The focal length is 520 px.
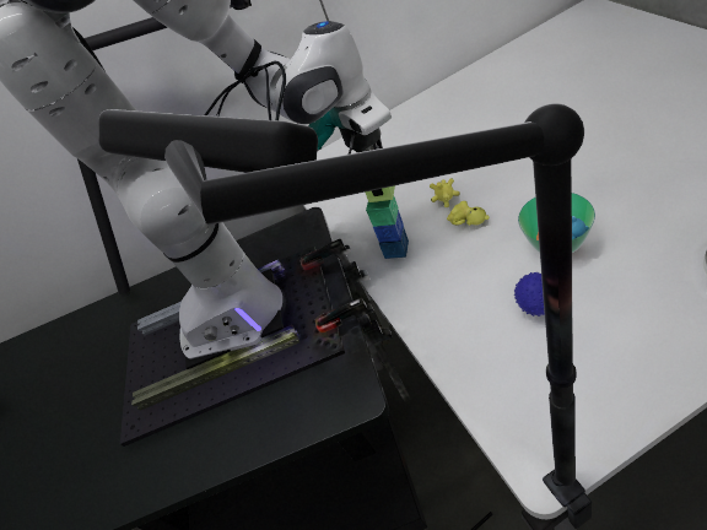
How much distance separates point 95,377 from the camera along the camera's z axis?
3.813 feet

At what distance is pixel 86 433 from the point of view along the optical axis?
1.064m

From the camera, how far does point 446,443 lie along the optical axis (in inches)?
65.84

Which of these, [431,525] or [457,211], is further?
[431,525]

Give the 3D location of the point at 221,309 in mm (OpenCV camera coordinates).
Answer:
(-243, 83, 980)

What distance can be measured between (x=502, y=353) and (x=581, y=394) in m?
0.157

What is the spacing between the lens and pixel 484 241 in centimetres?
119.1

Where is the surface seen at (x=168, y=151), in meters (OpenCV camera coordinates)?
(-0.109, -0.067, 0.316)

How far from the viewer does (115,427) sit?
3.442 feet

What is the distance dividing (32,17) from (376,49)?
42.14 inches

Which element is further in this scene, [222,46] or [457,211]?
[457,211]

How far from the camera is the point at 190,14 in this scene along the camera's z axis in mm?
713

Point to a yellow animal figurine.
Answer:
(473, 212)

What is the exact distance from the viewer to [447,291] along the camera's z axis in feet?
3.710

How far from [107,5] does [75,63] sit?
66.9 cm

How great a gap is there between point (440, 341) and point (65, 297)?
1.156 m

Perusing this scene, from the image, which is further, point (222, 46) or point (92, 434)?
point (92, 434)

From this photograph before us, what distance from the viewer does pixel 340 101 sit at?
0.930 metres
